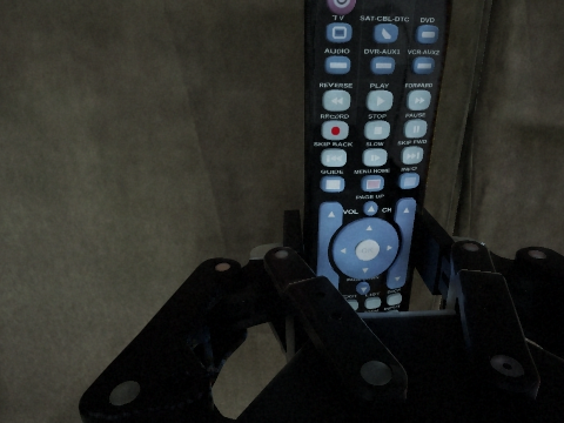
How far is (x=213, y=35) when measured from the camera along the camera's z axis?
0.171 meters

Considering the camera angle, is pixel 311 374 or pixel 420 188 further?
pixel 420 188

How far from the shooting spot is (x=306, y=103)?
0.127 metres

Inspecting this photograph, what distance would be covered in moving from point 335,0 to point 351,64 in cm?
1.8

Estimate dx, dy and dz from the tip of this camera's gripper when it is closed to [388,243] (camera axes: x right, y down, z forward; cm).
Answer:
(0.9, 0.6, -2.7)

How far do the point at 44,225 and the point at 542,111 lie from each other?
0.264 meters

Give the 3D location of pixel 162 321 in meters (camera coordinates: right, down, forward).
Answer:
(-0.029, 0.027, 0.097)

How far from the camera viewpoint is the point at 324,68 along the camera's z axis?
0.397ft

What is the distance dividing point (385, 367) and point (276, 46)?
14.5 centimetres

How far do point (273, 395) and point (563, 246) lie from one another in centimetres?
22.1

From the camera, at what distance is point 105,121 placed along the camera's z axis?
7.26 inches

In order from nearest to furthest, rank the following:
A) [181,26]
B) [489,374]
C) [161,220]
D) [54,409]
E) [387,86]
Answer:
[489,374]
[387,86]
[181,26]
[161,220]
[54,409]

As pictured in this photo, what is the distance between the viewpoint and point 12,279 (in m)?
0.222

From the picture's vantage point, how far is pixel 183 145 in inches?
7.38

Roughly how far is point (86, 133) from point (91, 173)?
19 millimetres

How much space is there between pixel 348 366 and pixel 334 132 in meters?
0.077

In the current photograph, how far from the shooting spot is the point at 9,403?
0.268 meters

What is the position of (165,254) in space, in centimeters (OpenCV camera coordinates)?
(-6.2, 2.3, 21.1)

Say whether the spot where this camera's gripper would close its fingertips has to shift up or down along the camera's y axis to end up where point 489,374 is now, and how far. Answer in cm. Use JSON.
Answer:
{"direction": "down", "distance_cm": 2.4}

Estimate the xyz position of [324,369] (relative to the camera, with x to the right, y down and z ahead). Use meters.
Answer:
(0.009, 0.034, 0.083)

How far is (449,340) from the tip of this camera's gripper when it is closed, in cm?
8.7

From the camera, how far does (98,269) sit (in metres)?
0.217

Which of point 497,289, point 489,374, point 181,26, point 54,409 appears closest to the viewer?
point 489,374

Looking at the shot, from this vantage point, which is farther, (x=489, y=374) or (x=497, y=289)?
(x=497, y=289)

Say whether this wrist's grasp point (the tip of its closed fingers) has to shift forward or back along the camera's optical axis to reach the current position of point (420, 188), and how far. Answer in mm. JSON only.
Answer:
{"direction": "back", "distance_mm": 31}

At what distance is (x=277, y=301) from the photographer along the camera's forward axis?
0.125 meters

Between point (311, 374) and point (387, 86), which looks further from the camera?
point (387, 86)
